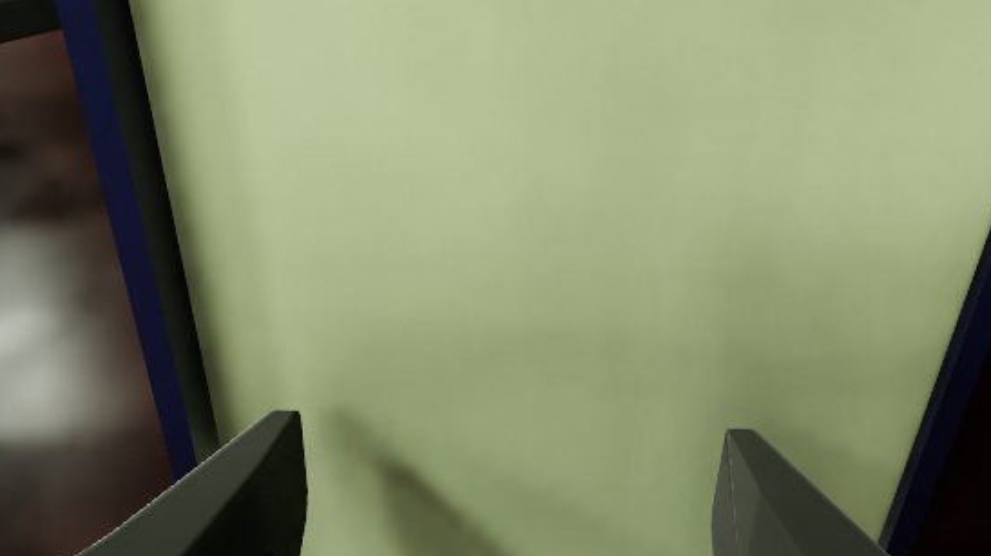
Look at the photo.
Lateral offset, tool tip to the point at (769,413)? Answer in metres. 0.029 right
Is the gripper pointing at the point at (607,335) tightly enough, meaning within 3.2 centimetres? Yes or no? Yes.
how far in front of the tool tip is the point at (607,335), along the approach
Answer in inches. 0.2
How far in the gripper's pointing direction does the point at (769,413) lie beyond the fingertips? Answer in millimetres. 6
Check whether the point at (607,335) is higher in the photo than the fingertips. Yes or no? Yes.
